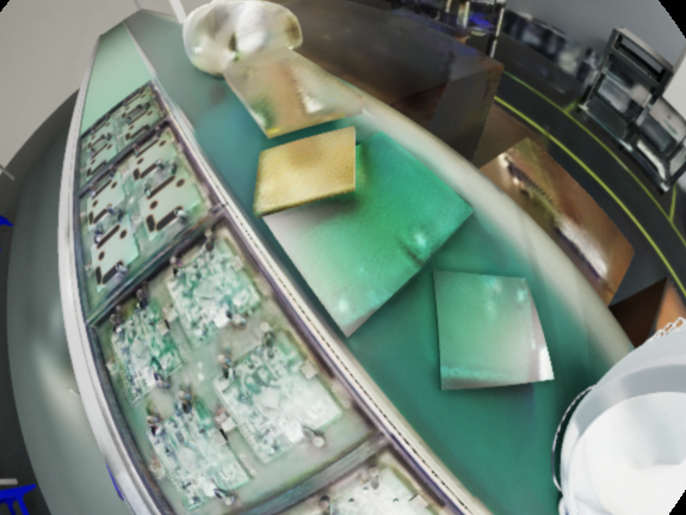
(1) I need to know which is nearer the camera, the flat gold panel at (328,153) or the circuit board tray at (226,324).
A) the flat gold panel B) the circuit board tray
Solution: B) the circuit board tray
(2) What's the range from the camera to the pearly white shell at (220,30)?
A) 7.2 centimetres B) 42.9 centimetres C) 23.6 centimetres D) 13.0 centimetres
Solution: B) 42.9 centimetres
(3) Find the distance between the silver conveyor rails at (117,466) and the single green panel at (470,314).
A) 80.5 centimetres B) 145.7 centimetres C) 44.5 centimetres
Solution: C) 44.5 centimetres
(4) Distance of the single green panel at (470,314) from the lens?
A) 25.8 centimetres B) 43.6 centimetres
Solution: A) 25.8 centimetres
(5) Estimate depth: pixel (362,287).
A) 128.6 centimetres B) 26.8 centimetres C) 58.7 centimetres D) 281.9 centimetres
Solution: B) 26.8 centimetres
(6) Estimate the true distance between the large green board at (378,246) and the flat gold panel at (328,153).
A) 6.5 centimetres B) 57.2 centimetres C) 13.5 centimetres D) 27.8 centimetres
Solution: C) 13.5 centimetres
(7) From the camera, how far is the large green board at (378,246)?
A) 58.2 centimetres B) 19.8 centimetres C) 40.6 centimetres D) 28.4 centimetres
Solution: D) 28.4 centimetres
